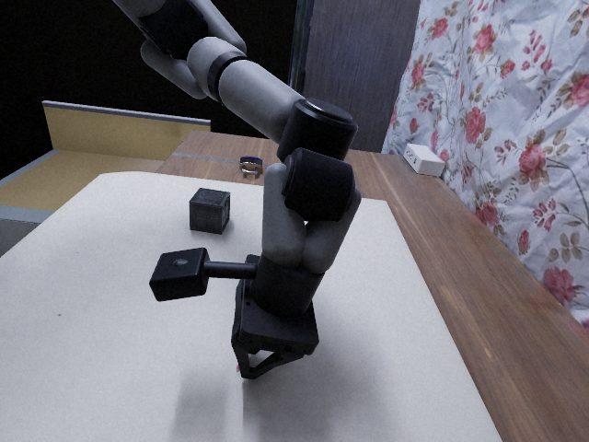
How far is the dark grey block located at 213,219 from the surface at 532,424? Answer in mm. Digits only. 479
How far do you reckon the white power socket box located at 417,160 is from the silver padlock located at 246,168? Answer in mm. Digits only. 491
Along the viewing direction, how far away is the dark grey block located at 213,219? Answer in mm. Digits only. 558
Work out how far the surface at 539,246 is from the camera's viewpoint. Answer in mm. Digits only. 598
How much further away from here is the white power socket box located at 417,160 than the silver padlock located at 246,168? Answer in mm. Digits only. 151
Tell me which of the surface at 329,122 and the surface at 420,330 sits nearer to the lens. surface at 329,122
